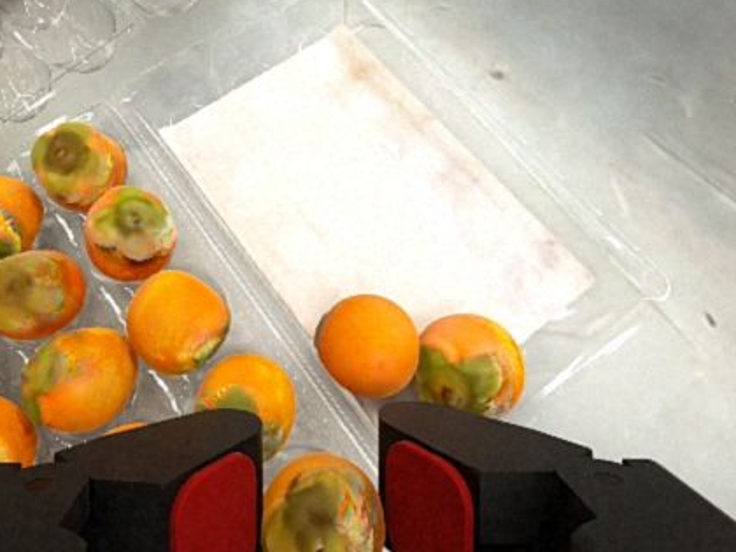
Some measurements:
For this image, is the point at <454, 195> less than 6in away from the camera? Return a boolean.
False
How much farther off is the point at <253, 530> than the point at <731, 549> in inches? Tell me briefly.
It's 1.4in deeper.
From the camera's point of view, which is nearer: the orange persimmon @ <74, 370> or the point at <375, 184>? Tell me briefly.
Closer: the orange persimmon @ <74, 370>
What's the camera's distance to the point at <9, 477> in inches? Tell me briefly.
Roughly 4.6in from the viewpoint.
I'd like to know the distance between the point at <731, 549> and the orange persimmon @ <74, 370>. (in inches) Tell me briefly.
Approximately 7.5in.
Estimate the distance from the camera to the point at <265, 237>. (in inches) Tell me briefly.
About 10.3in.
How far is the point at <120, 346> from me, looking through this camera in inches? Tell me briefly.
It's 8.2in away.
